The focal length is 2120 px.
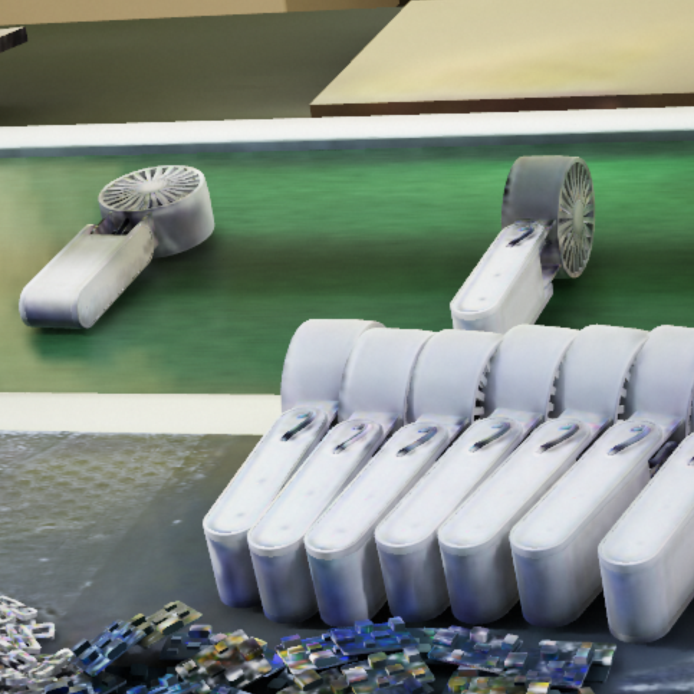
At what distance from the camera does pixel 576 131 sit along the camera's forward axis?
4.537ft

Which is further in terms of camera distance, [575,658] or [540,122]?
[540,122]

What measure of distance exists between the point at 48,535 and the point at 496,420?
21.3 cm

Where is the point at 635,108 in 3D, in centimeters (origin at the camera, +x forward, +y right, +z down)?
(141.0, 19.2, -15.8)

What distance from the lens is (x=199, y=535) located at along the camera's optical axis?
3.084 feet

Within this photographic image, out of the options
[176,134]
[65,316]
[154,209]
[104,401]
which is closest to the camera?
[104,401]

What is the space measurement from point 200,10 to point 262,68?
111.1cm

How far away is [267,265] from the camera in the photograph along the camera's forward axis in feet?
4.103

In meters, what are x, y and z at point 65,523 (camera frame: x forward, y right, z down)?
(0.967, -0.129, 0.081)

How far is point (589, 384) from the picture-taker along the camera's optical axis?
35.63 inches

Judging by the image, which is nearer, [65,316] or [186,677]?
[186,677]

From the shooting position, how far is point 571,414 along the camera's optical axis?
0.905 metres

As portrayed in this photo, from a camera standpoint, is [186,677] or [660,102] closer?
[186,677]

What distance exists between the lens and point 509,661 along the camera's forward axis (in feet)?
2.609

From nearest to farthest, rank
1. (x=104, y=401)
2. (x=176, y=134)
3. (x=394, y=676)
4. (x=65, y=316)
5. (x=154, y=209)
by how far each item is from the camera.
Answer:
(x=394, y=676) < (x=104, y=401) < (x=65, y=316) < (x=154, y=209) < (x=176, y=134)

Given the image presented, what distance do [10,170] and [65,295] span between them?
0.328m

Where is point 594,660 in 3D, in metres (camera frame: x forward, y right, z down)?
(0.798, 0.093, 0.118)

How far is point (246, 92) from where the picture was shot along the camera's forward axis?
1.648 metres

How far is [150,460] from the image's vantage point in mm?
1017

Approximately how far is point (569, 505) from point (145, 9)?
81.58 inches

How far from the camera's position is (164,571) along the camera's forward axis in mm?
914

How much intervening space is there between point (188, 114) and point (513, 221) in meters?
0.527

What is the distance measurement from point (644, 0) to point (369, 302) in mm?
570
